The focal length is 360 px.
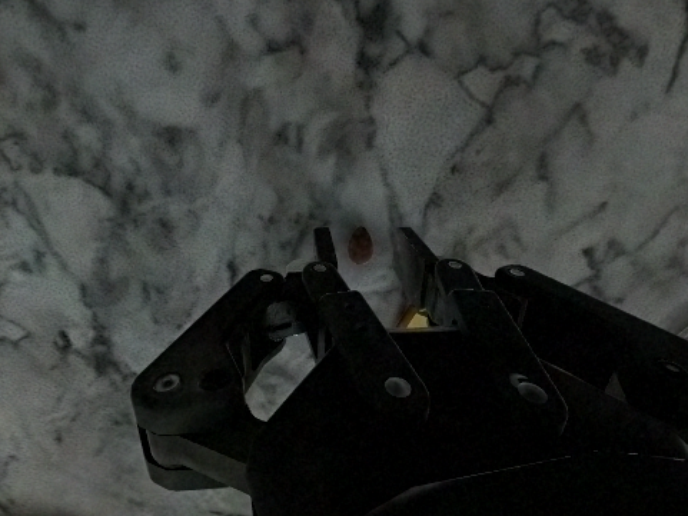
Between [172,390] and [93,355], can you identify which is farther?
[93,355]

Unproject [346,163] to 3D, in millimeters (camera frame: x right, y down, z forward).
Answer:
(0, -46, 166)

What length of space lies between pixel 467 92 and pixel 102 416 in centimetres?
27.2

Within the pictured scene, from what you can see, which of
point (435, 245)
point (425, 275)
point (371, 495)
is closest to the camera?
point (371, 495)

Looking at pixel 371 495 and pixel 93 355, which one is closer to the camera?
pixel 371 495

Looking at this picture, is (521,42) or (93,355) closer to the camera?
(521,42)

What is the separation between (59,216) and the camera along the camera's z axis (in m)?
0.156

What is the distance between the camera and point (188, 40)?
0.132 metres

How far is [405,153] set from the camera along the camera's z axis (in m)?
0.168

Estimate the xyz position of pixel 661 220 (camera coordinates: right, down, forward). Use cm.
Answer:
(15.8, -2.2, 20.5)

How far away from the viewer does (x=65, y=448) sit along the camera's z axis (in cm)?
22.3

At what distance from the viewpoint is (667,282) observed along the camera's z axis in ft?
0.734

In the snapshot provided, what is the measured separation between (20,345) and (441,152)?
9.73 inches

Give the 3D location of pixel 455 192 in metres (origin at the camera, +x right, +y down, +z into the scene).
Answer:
(0.052, -0.034, 0.181)

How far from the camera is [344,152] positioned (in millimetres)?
163

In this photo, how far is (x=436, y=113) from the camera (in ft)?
0.532

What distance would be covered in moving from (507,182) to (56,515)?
36.6 centimetres

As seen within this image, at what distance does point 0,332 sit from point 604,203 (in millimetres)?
325

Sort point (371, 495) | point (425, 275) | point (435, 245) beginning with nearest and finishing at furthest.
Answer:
point (371, 495) < point (425, 275) < point (435, 245)

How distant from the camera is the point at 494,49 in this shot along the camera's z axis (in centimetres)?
15.3

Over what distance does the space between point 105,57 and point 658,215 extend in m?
0.272

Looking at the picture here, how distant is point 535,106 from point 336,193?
3.79 inches

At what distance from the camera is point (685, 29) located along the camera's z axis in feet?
0.532
